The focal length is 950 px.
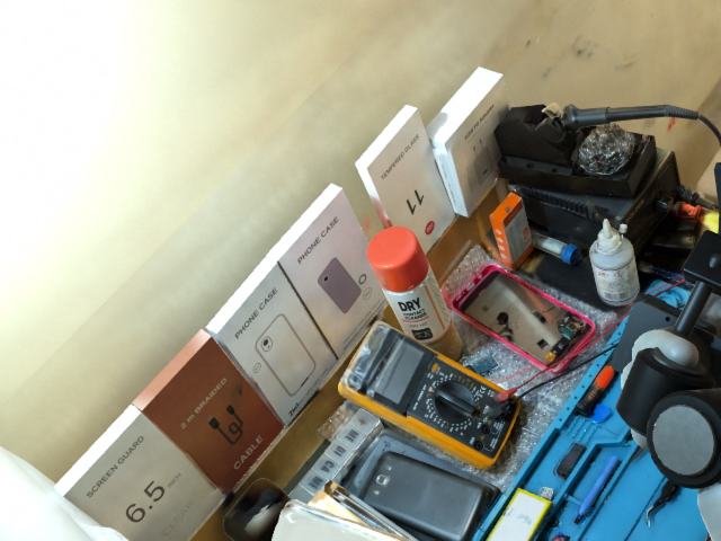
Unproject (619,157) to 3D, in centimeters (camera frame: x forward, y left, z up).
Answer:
(103.6, -28.1, 12.3)

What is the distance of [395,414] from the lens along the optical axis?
0.99 meters

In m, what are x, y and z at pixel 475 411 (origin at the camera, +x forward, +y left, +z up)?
(1.002, -0.122, -0.149)

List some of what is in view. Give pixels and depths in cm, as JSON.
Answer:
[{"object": "reddish-brown box", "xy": [190, 399], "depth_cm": 90.4}, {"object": "yellow edged phone battery", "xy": [512, 528], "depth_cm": 94.5}, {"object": "yellow multimeter", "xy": [466, 418], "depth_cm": 99.6}, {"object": "white case box", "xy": [276, 345], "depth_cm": 96.5}, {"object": "soldering iron", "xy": [605, 115], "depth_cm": 100.9}]

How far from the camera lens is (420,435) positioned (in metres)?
1.00

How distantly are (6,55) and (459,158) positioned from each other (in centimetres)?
51.8

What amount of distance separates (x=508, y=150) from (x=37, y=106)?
1.836 feet

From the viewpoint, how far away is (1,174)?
734 mm

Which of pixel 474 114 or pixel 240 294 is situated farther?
pixel 474 114

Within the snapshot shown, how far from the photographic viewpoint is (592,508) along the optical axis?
0.94 meters

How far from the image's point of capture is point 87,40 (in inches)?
29.21

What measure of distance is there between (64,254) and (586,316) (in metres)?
0.58

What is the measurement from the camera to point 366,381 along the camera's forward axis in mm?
990

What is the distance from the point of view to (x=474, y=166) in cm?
109.2

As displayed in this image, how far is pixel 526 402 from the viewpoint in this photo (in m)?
1.04

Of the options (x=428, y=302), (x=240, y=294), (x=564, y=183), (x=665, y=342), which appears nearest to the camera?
(x=665, y=342)

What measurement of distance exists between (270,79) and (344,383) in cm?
31.7

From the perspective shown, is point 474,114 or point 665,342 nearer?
point 665,342
